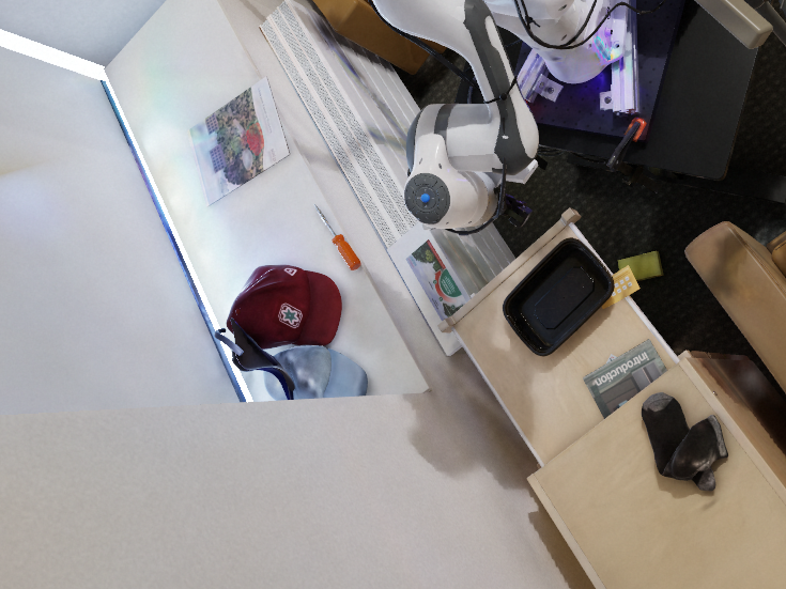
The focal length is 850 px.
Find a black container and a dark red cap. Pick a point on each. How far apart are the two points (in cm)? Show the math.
Black container: pixel (582, 281), depth ≈ 168.2 cm
Dark red cap: pixel (310, 311), depth ≈ 188.0 cm
Difference across the image ≈ 58.2 cm
Depth difference = 188.0 - 168.2 = 19.8 cm
Distance = sqrt(difference across the image^2 + depth difference^2) = sqrt(58.2^2 + 19.8^2) = 61.5 cm
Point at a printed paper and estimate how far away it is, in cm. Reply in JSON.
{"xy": [224, 161], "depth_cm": 208.0}
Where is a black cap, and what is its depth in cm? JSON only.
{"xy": [253, 355], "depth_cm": 184.4}
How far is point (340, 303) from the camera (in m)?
1.85
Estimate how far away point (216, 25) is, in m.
2.16
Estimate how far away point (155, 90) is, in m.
2.24
